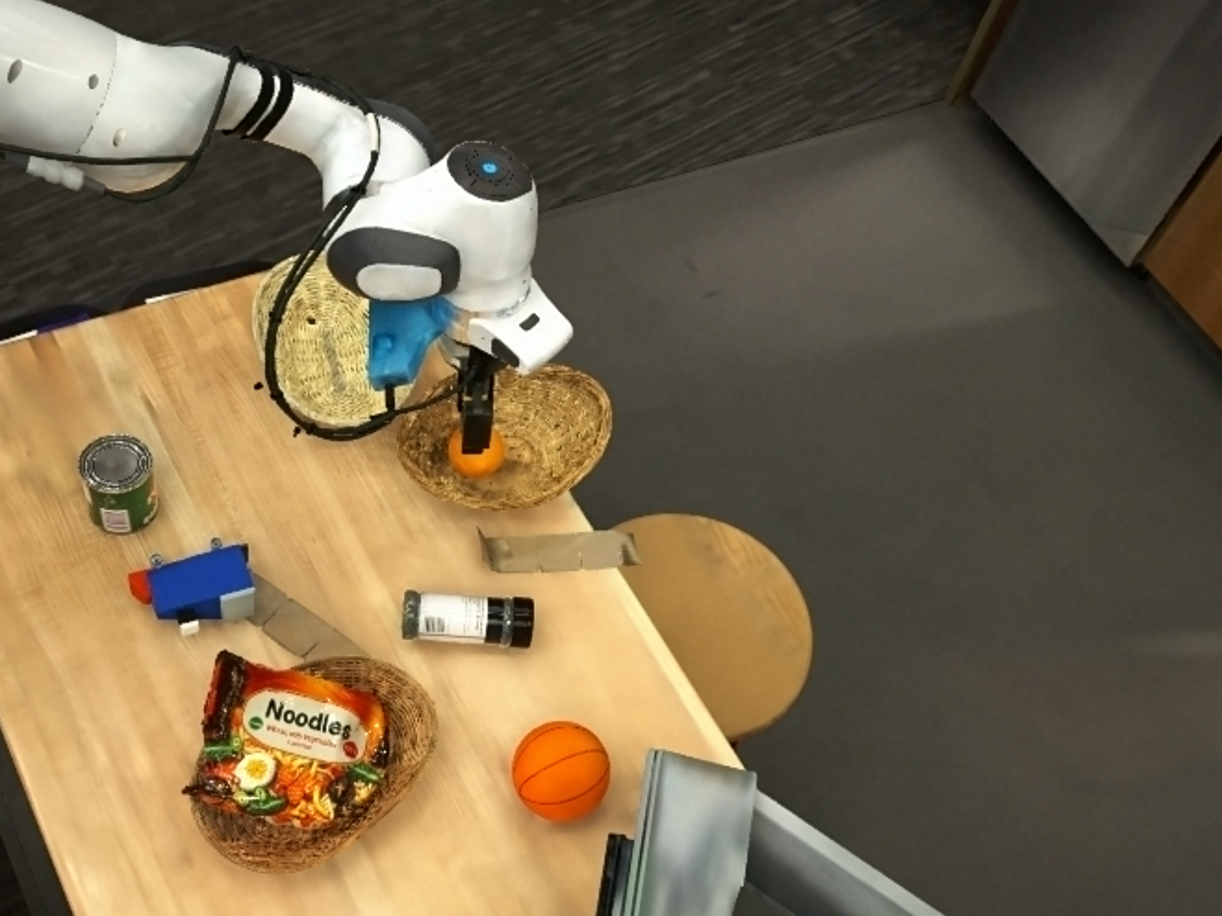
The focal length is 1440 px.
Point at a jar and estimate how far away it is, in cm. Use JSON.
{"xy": [438, 614], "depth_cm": 136.6}
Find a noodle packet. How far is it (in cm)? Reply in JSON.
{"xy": [284, 770], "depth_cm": 122.9}
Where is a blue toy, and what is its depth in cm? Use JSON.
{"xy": [206, 596], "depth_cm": 132.8}
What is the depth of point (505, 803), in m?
1.322
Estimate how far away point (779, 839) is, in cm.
124.0
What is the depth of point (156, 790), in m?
1.271
